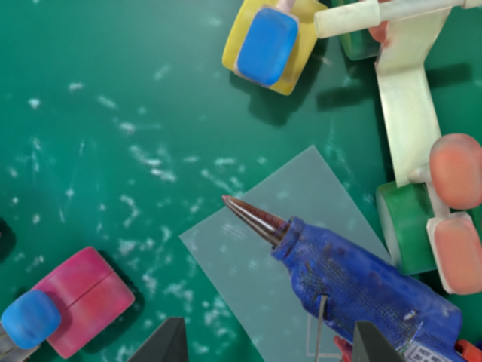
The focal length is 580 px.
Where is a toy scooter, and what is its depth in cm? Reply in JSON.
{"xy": [90, 299], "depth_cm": 19.5}
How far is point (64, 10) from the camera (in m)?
0.218
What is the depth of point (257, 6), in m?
0.181
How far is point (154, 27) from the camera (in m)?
0.216
